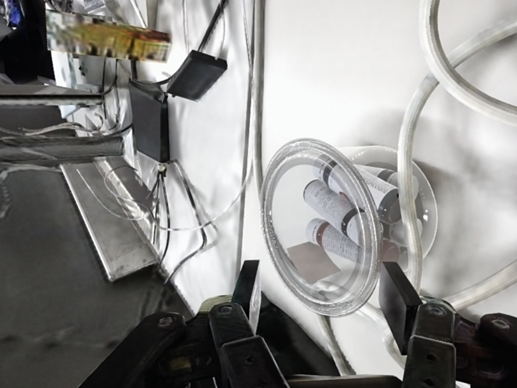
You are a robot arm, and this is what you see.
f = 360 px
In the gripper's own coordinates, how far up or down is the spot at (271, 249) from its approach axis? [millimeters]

down by 40

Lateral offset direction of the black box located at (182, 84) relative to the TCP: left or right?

left

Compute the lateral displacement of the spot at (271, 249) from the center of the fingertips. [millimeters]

left by 30

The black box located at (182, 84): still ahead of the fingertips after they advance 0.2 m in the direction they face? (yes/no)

yes

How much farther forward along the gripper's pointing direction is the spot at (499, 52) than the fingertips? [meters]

0.068

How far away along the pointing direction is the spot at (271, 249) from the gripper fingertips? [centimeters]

11.5

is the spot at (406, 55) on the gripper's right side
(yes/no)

yes

